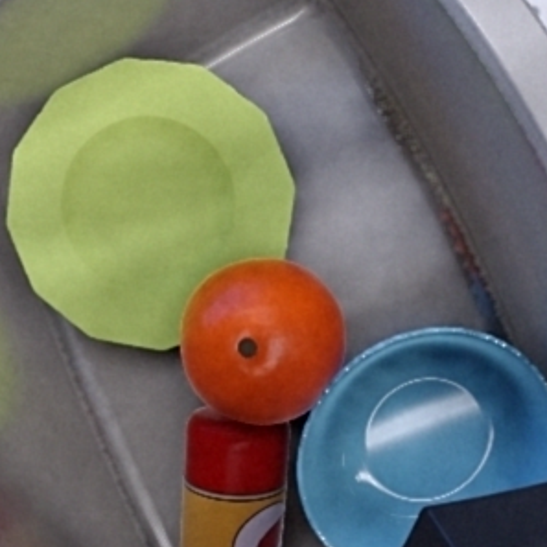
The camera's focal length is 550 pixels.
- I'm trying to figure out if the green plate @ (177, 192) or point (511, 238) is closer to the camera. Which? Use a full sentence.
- Between the green plate @ (177, 192) and point (511, 238), the one more in the foreground is point (511, 238).
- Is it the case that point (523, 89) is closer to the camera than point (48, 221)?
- Yep.
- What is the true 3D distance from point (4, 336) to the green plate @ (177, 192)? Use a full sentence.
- Point (4, 336) and the green plate @ (177, 192) sit about 8 cm from each other.
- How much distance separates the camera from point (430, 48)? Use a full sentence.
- Measured from the camera, point (430, 48) is 12 cm away.
